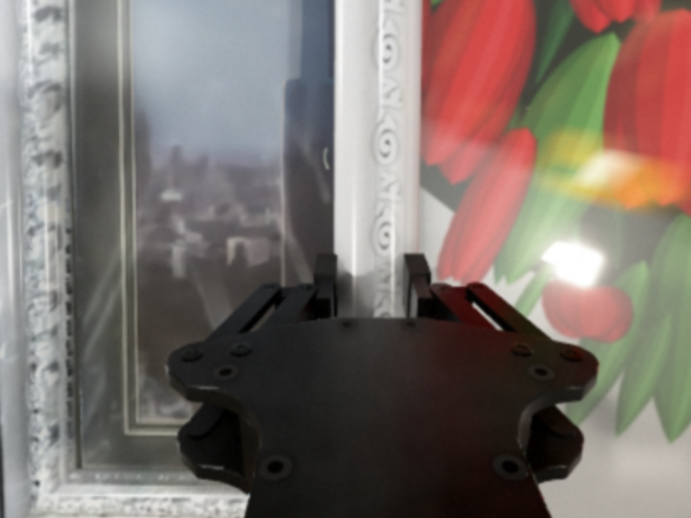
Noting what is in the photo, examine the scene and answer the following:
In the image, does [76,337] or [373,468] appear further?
[76,337]

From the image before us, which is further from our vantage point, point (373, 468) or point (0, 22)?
point (0, 22)

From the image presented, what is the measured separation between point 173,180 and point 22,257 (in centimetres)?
6.8

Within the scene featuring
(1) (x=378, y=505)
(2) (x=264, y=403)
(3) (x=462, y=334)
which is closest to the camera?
(1) (x=378, y=505)

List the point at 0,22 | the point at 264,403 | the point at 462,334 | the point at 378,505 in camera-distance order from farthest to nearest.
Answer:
the point at 0,22 → the point at 462,334 → the point at 264,403 → the point at 378,505

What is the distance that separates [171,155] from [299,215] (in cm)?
5.9

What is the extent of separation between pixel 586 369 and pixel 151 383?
182mm

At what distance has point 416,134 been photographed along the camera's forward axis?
0.17 m

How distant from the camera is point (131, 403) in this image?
0.23m

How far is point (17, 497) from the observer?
8.62 inches

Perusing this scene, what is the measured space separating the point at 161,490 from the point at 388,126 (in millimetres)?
179

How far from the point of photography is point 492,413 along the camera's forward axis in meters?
0.09

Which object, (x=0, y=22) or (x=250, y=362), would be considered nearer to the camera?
(x=250, y=362)

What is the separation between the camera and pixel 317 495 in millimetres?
74

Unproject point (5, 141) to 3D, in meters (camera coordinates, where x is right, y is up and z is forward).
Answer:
(-0.135, 0.047, 0.204)

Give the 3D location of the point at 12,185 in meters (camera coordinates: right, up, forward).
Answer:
(-0.134, 0.030, 0.206)

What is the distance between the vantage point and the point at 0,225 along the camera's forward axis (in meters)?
0.21

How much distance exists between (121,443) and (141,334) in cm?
5.0

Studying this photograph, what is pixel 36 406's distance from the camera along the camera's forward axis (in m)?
0.22

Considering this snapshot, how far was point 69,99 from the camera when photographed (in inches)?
8.32

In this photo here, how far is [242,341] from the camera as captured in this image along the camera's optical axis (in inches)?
4.48

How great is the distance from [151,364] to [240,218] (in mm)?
74

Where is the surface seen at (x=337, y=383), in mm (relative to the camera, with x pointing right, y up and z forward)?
(-1, -24, 99)
